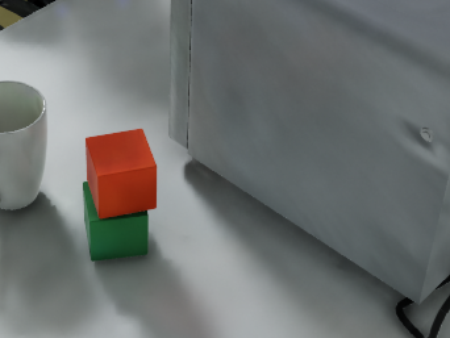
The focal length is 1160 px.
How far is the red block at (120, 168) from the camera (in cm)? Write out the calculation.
Actual span ≈ 6.8 cm
Edges: (115, 132), (128, 214)
Apparent span = √((128 - 115)² + (214 - 132)²) = 83 px
Distance = focal length · actual span / apparent span = 1160 · 6.8 / 83 = 95.0 cm
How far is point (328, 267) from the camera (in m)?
0.997
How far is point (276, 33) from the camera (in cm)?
90.4
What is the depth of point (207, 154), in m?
1.049
